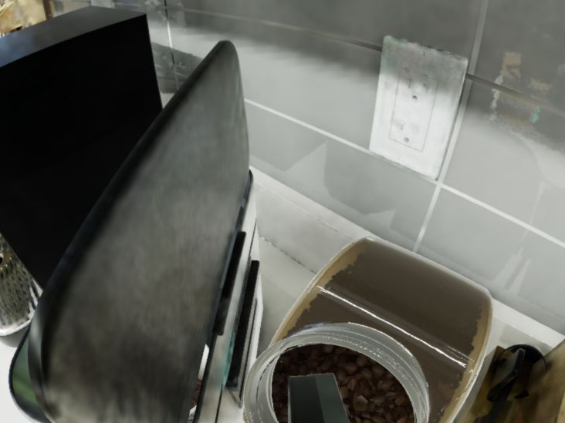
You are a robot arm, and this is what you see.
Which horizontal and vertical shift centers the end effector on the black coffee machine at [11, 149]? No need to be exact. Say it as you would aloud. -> twenty-six centimetres to the left; nine centimetres up
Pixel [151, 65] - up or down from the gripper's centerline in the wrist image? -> up
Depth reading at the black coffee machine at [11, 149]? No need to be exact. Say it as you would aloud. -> twenty-six centimetres
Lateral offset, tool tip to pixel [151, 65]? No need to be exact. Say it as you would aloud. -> fourteen centimetres to the left
